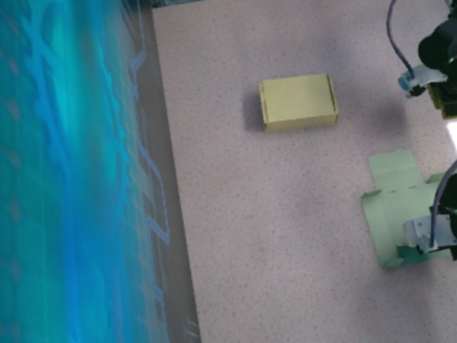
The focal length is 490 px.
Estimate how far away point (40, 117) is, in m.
0.39
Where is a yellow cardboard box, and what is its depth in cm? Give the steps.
Pixel: (316, 105)
Opposite edges: (261, 107), (334, 97)
Apparent size = sqrt((334 - 261)^2 + (107 - 97)^2) = 74 px
Real size: about 15.5 cm
Depth = focal length * real size / apparent size = 490 * 15.5 / 74 = 102.6 cm
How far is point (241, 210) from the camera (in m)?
0.97
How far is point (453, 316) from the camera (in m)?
0.90
